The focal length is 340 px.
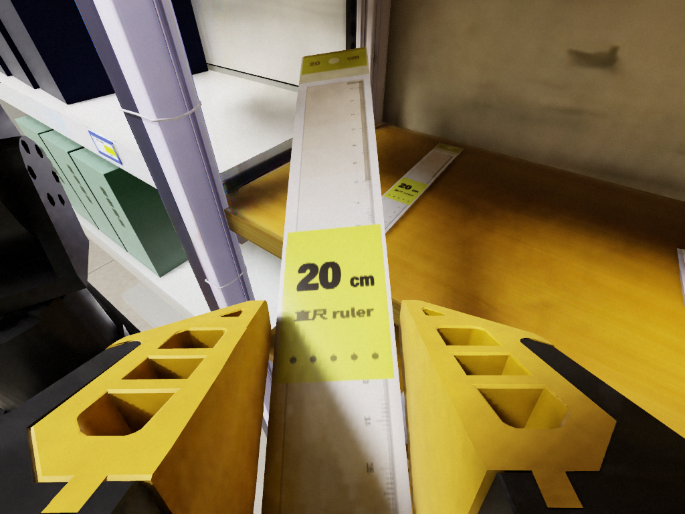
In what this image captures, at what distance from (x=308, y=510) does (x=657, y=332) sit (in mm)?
290

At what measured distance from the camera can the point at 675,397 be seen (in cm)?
20.9

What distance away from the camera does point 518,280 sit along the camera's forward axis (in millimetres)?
283

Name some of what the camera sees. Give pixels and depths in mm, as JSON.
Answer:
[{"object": "yellow label ruler", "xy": [322, 278], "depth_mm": 106}, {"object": "blue bordered price tag", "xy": [111, 153], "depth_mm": 461}]

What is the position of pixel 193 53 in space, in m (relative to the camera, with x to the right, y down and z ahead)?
(-0.293, -0.401, 0.661)

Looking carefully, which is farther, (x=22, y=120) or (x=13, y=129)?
(x=22, y=120)

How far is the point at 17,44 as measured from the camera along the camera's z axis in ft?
1.833

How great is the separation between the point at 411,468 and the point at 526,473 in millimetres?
51

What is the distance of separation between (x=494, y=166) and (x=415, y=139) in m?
0.120

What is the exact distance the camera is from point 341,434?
0.276 ft

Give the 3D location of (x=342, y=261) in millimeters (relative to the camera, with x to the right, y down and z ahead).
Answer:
(0, 1, 108)

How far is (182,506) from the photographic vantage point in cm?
4.3

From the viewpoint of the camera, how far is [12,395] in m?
0.159

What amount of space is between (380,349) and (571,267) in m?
0.277

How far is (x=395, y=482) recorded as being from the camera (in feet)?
0.256

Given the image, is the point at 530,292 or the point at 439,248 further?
the point at 439,248

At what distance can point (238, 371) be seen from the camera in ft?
0.223
